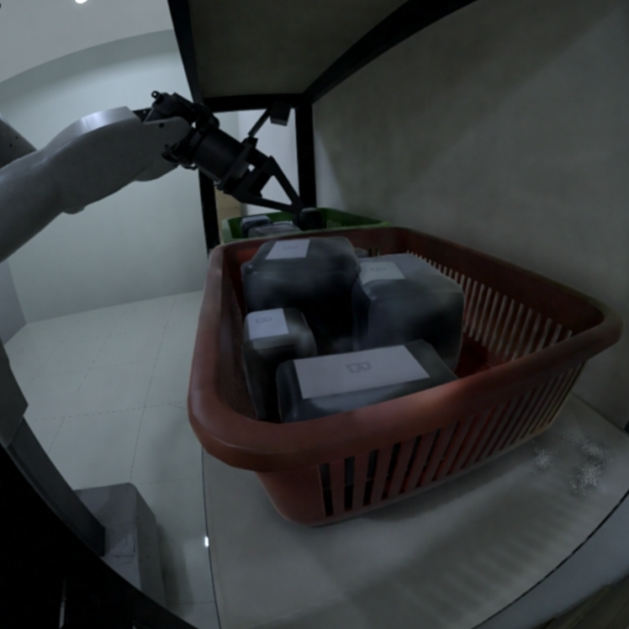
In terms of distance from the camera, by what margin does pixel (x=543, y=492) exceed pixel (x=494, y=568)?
0.033m
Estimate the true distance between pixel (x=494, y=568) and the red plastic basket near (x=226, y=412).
0.151m
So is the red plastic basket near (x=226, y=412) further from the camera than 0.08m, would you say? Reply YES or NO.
YES
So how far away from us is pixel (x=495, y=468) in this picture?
0.166m
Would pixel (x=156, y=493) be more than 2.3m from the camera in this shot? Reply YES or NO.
NO
